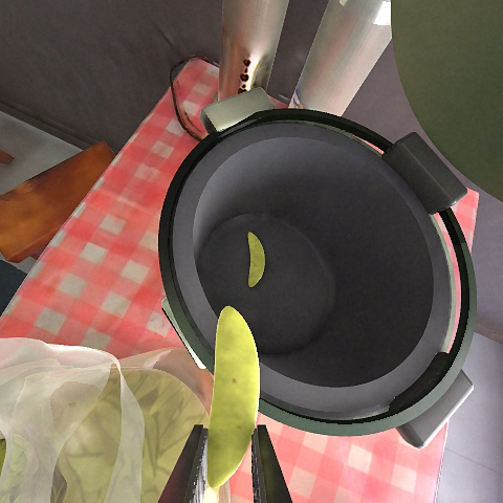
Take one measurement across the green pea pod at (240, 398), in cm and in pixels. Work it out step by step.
Physical size: about 2.4 cm
Opposite edges: (212, 396), (258, 400)
Size in the image = sqrt((258 - 212)^2 + (400 - 396)^2) = 46 px
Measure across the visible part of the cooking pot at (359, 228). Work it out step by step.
Physical size: about 26.0 cm
Opposite edges: (196, 166), (428, 366)
Size in the image = sqrt((428 - 196)^2 + (366 - 166)^2) = 306 px
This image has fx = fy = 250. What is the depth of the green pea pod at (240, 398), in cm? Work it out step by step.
Distance from the camera = focal length * physical size / size in the image = 250 * 2.4 / 46 = 13.0 cm
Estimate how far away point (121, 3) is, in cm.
54.2
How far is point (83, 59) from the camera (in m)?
0.734
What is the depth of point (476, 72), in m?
0.172
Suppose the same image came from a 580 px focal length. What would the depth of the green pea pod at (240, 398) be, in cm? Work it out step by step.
Distance from the camera = focal length * physical size / size in the image = 580 * 2.4 / 46 = 30.3 cm
